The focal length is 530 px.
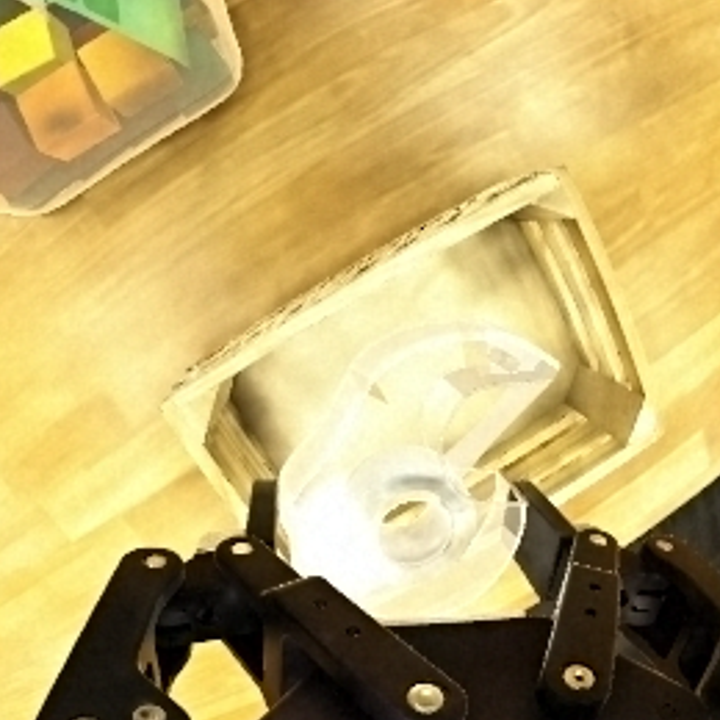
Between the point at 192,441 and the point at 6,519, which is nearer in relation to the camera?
the point at 192,441

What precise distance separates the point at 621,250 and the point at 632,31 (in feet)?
0.380

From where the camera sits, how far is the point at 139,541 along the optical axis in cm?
23.5

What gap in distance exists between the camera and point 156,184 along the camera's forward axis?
20.3 centimetres

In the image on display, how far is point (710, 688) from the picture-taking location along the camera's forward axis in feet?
0.237

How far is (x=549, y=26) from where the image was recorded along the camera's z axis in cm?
20.8

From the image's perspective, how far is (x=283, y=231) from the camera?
21.4 centimetres

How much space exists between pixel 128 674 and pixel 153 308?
0.566 ft

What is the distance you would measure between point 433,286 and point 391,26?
0.384ft

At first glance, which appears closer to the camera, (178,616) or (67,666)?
(67,666)

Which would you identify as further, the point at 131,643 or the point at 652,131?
the point at 652,131

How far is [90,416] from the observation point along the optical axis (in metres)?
0.219

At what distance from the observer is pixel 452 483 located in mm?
145

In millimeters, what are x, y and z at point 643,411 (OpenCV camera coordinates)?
(110, 16, 185)

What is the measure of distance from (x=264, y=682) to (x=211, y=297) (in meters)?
0.160

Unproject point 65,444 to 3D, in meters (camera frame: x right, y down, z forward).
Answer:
(-0.138, 0.038, 0.220)

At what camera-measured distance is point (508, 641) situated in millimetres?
85
